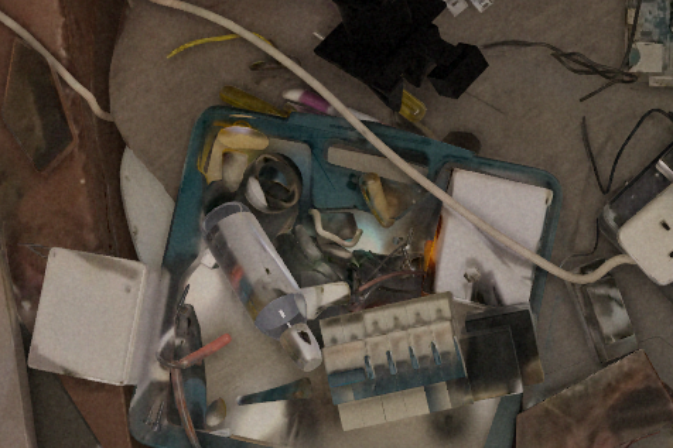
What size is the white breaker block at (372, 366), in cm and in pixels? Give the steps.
Real span ≈ 11.5 cm
Endpoints: (326, 377), (460, 347)
Span in the image = sqrt((460 - 326)^2 + (377 - 347)^2) = 137 px
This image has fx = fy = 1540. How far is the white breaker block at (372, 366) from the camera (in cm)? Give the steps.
Depth = focal length * real span / span in the image = 1540 * 11.5 / 137 = 129.3 cm
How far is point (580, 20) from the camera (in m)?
1.41
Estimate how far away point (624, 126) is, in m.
1.40
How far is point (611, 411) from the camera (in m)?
1.31
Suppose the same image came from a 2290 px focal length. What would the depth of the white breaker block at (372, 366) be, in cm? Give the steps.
Depth = focal length * real span / span in the image = 2290 * 11.5 / 137 = 192.2 cm
